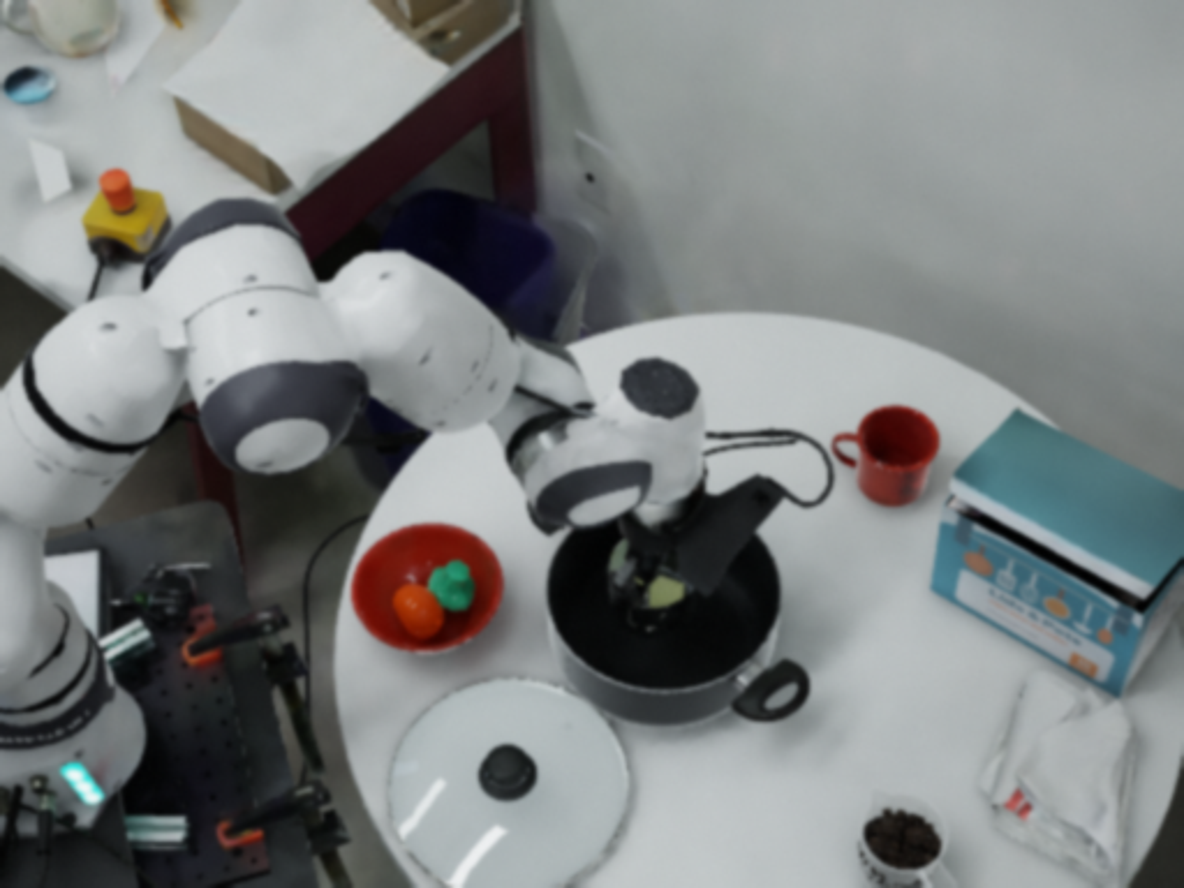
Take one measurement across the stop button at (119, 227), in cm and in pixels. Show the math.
Physical size ≈ 10.3 cm
Endpoints: (102, 258), (143, 189)
Apparent size = √((143 − 102)² + (258 − 189)²) = 80 px
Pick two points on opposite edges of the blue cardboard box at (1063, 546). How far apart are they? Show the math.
Physical size ≈ 22.2 cm
Endpoints: (1012, 637), (1114, 458)
Apparent size = √((1114 − 1012)² + (637 − 458)²) = 206 px
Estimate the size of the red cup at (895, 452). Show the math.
Physical size ≈ 11.0 cm
Endpoints: (855, 482), (934, 425)
Apparent size = √((934 − 855)² + (482 − 425)²) = 97 px
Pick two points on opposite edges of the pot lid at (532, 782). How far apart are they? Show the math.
Physical size ≈ 24.6 cm
Endpoints: (388, 782), (631, 782)
Apparent size = 631 − 388 = 243 px
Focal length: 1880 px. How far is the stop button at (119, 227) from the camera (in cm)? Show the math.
Depth = focal length × physical size ÷ apparent size = 1880 × 10.3 ÷ 80 = 242.1 cm
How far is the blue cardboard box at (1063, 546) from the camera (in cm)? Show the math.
Depth = focal length × physical size ÷ apparent size = 1880 × 22.2 ÷ 206 = 202.6 cm
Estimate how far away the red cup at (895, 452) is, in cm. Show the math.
Depth = focal length × physical size ÷ apparent size = 1880 × 11.0 ÷ 97 = 213.2 cm
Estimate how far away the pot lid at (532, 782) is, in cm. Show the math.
Depth = focal length × physical size ÷ apparent size = 1880 × 24.6 ÷ 243 = 190.3 cm
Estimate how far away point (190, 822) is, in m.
1.774
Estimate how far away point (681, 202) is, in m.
2.754
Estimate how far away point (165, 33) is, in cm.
262.0
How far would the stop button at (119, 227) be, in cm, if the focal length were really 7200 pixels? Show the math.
Depth = focal length × physical size ÷ apparent size = 7200 × 10.3 ÷ 80 = 927.0 cm
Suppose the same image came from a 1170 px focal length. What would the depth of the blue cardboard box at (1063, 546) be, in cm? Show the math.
Depth = focal length × physical size ÷ apparent size = 1170 × 22.2 ÷ 206 = 126.1 cm
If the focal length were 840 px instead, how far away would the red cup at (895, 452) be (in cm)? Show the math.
Depth = focal length × physical size ÷ apparent size = 840 × 11.0 ÷ 97 = 95.3 cm
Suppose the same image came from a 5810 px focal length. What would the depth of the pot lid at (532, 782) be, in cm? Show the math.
Depth = focal length × physical size ÷ apparent size = 5810 × 24.6 ÷ 243 = 588.2 cm
